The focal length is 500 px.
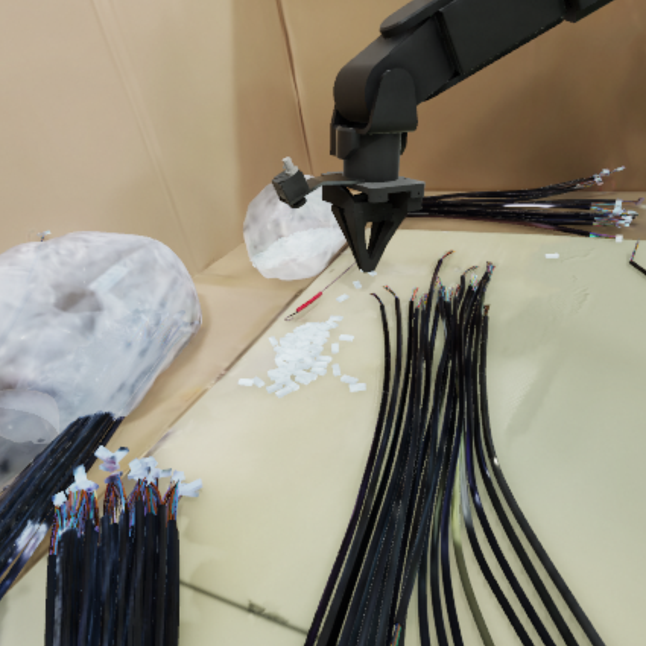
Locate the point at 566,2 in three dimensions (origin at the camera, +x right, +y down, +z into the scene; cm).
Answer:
(21.9, -28.9, 44.2)

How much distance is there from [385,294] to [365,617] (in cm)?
36.5

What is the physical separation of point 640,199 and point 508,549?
1.905ft

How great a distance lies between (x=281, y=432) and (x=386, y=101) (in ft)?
0.994

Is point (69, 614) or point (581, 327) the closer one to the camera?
point (69, 614)

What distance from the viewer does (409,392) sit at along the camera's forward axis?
408 millimetres

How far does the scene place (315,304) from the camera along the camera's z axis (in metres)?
0.572

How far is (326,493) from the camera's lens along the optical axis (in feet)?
1.131

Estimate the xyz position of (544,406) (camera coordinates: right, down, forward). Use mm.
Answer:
(172, 64, 387)

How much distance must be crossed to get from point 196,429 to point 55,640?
0.189 m

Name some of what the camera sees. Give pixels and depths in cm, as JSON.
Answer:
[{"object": "plastic bag", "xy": [46, 319], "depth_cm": 38.3}]

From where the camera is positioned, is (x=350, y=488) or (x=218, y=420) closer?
(x=350, y=488)

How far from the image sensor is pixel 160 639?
246mm

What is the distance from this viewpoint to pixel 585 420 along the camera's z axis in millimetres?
369

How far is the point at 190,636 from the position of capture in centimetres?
27.5

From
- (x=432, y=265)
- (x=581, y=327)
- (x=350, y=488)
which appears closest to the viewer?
(x=350, y=488)

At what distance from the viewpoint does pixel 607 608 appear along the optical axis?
26.0 centimetres

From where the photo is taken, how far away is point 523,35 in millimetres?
448
